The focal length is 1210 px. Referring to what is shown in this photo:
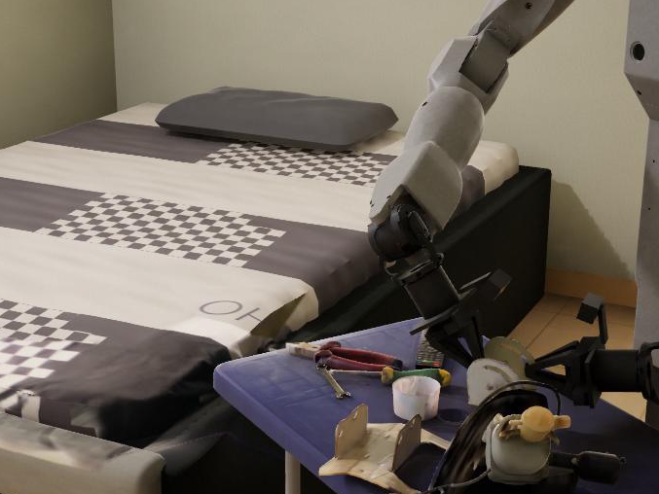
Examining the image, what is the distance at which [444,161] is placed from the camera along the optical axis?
1720 mm

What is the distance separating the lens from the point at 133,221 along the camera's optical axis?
3022 mm

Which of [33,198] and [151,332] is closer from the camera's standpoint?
[151,332]

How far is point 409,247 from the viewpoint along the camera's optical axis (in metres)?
1.628

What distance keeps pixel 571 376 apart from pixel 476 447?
198 mm

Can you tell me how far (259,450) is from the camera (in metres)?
2.282

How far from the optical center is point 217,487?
212.7cm

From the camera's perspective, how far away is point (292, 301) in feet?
8.333

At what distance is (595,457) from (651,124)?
604mm

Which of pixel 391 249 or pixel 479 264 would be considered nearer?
pixel 391 249

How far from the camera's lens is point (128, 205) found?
3136 mm

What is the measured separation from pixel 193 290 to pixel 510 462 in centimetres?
124.5

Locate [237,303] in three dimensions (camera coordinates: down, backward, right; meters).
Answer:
(0.117, -2.481, -0.189)

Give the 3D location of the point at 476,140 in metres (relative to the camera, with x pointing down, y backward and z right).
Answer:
(-0.159, -1.813, 0.219)

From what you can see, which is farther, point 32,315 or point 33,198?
point 33,198

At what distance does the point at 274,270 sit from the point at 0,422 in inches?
30.09

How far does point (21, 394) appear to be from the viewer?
2.147m

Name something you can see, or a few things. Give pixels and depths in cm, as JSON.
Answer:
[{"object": "grey pillow", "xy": [343, 137], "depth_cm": 359.2}, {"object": "beige metal bracket", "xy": [369, 459], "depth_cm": 155.1}, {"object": "silver electric motor", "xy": [514, 434], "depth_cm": 145.0}, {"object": "red handled pliers", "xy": [325, 352], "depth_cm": 186.5}]
